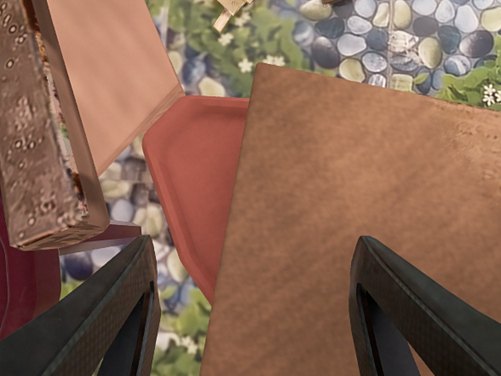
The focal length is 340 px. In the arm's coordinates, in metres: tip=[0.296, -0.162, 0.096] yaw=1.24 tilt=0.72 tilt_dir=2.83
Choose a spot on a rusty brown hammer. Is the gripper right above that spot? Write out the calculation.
Rusty brown hammer: at (17, 54)
Where the gripper would land: (246, 238)
Gap right in the image ≈ -0.119 m
Gap up in the image ≈ 0.097 m
Image right, in the arm's axes = (cos(yaw), sin(yaw)) = (cos(1.24), sin(1.24)) = (0.325, 0.946)
Image up, in the arm's axes = (-sin(yaw), cos(yaw)) = (-0.946, 0.325)
Move = gap right × image right + gap up × image up = -0.119 × (0.325, 0.946) + 0.097 × (-0.946, 0.325) = (-0.130, -0.081) m
Goal = tip + move = (0.296, -0.162) + (-0.130, -0.081) = (0.166, -0.243) m
Distance to move = √((-0.130)² + (-0.081)²) = 0.153 m
Lined up (within 0.02 m)? 0.153 ≥ 0.02, so no
